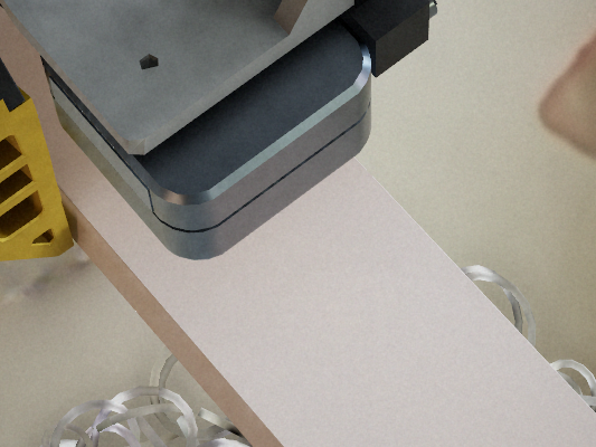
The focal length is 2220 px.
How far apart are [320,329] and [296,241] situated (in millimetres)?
19

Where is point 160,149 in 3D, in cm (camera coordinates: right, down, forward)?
(-2.1, -1.2, 34.4)

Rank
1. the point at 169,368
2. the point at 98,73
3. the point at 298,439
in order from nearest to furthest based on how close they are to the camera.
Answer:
the point at 98,73 → the point at 298,439 → the point at 169,368

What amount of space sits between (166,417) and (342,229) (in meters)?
0.095

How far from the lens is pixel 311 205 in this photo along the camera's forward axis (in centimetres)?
44.2

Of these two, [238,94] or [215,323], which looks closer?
[238,94]

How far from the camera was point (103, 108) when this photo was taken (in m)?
0.338

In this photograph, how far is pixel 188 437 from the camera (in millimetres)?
496

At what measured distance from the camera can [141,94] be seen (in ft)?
1.112

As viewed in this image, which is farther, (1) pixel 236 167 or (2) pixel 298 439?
(2) pixel 298 439

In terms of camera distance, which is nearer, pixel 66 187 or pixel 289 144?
pixel 289 144

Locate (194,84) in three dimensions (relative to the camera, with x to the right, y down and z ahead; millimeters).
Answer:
(-16, -21, 339)

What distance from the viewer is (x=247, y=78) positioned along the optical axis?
1.130 ft

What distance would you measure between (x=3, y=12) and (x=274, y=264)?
0.268 ft

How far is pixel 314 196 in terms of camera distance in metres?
0.443

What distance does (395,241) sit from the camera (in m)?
0.438

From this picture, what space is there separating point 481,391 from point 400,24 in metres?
0.100

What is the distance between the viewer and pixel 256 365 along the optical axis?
0.428 meters

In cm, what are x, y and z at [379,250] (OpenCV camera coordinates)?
(1.6, 0.5, 43.7)

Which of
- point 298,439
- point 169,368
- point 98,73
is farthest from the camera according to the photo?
point 169,368

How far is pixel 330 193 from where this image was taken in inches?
17.45
